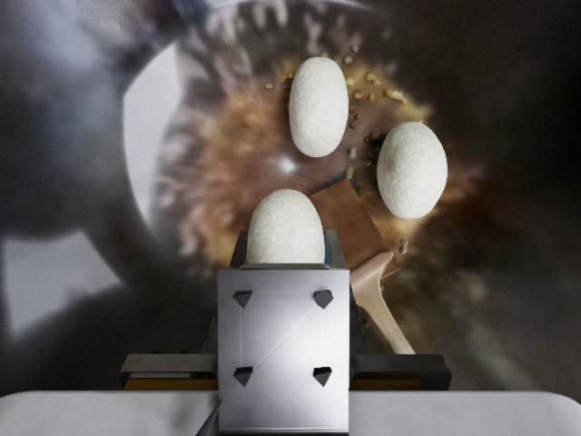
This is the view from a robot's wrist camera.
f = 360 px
**Question:** Tell me: point [383, 75] or point [18, 332], which is nearer the camera?
**Answer:** Point [18, 332]

**Question:** Tell me: point [320, 260] or point [76, 45], which is nearer the camera?
**Answer:** Point [320, 260]

**Question:** What's the distance to point [508, 232] from the camera position?
**Answer:** 243 millimetres

**Question:** Work out how far point [76, 45] is from point [383, 75].
**Answer:** 198 millimetres

**Question:** How far does point [123, 185] sit from point [145, 46]?
**Answer:** 89 millimetres

**Question:** Say the depth of point [123, 185].
**Answer:** 234 millimetres

**Question:** What's the range from the camera to point [145, 46]?
**Answer:** 229 millimetres

**Question:** Distance from point [508, 232] to point [320, 260]?
**Answer:** 159 millimetres

